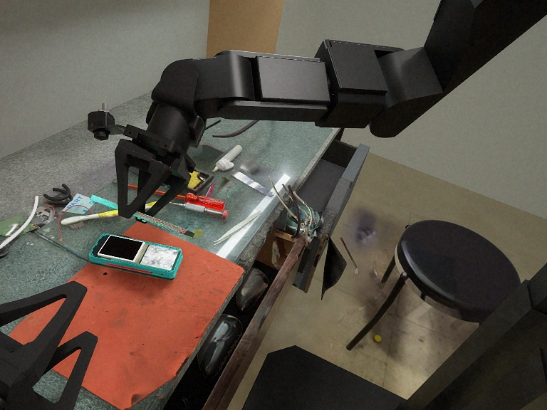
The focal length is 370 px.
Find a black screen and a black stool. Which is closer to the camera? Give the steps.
Black screen: at (130, 250), depth ≈ 54.3 cm
Black stool: at (465, 279), depth ≈ 104.8 cm
Compare the depths: 54.3 < 104.8
Answer: black screen
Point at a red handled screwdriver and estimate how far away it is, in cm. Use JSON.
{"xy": [216, 204], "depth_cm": 66.0}
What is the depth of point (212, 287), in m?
0.543
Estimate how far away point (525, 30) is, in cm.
42.4
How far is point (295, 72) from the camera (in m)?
0.487
